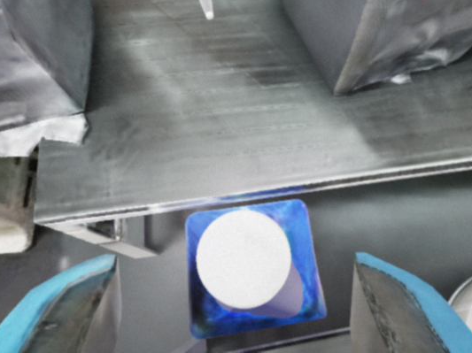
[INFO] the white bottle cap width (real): 3.8 cm
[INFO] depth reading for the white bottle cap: 12.3 cm
